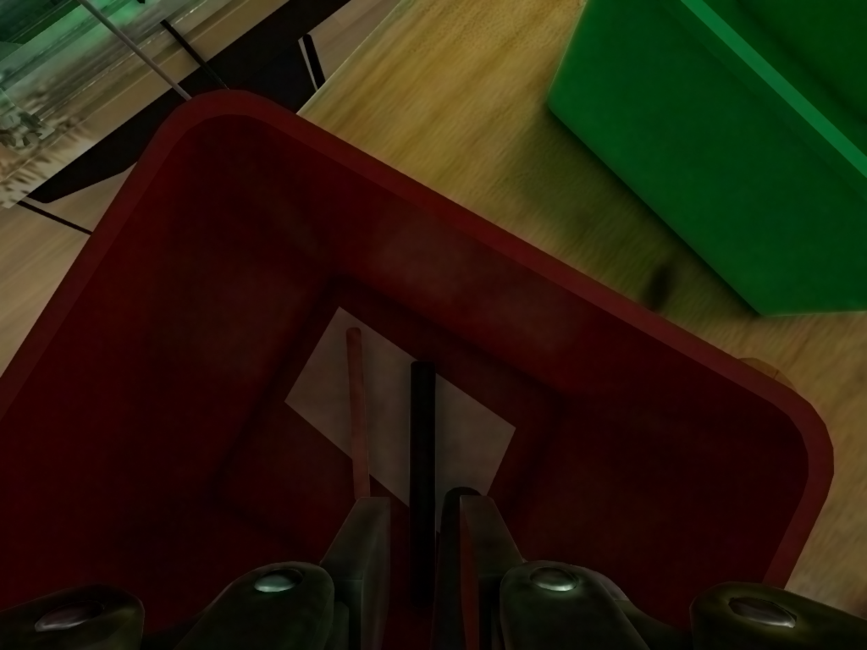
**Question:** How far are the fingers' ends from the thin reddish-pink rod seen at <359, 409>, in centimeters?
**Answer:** That's about 7.3 cm.

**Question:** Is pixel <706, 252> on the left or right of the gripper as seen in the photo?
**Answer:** Right.

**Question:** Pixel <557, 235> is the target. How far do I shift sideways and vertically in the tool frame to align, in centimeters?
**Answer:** To center pixel <557, 235> on the tool axis, the gripper moves 5.4 cm to the right and 9.5 cm up.

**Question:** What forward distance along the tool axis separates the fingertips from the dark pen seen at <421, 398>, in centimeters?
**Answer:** About 6.0 cm along the axis.

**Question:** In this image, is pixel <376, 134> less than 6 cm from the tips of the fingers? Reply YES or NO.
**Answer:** NO

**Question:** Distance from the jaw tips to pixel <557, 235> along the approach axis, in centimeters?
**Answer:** 7.3 cm from the fingertips.

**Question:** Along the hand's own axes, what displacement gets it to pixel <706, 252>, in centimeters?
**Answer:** Move 11.2 cm to the right, 8.6 cm up and 6.7 cm forward.

